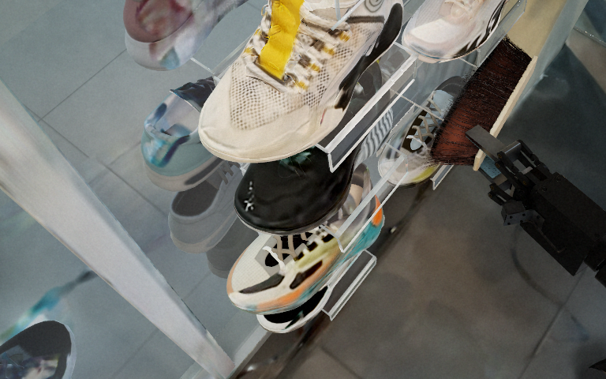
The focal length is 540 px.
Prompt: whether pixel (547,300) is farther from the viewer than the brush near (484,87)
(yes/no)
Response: yes

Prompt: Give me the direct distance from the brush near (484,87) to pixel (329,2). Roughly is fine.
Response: 50 cm

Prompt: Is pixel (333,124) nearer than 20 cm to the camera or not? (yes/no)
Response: no

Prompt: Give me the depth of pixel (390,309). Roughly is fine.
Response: 109 cm

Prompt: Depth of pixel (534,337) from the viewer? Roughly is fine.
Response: 105 cm

